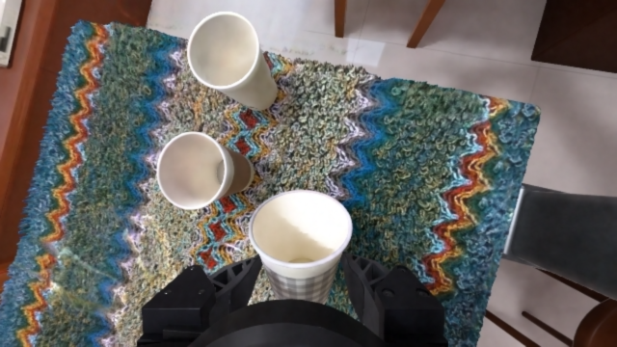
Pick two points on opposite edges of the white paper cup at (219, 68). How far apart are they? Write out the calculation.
Physical span ≈ 6.8 cm
Edges: (195, 77), (262, 53)
Span in the image = √((262 − 195)² + (77 − 53)²) = 71 px
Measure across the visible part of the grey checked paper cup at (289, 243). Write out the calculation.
Physical span ≈ 5.9 cm
Edges: (249, 240), (342, 249)
Span in the image = √((342 − 249)² + (249 − 240)²) = 93 px
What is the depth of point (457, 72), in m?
0.867
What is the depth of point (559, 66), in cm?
81.1
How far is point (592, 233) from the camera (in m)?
0.195
